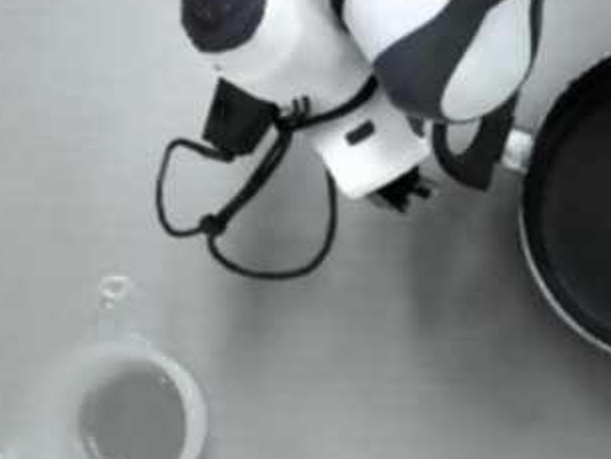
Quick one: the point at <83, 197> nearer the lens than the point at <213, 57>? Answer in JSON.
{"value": false}

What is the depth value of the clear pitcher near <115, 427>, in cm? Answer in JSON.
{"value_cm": 159}

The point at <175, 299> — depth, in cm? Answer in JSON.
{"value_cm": 160}

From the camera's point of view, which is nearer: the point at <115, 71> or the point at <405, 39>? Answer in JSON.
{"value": "point at <405, 39>"}

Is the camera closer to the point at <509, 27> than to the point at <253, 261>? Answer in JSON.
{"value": true}

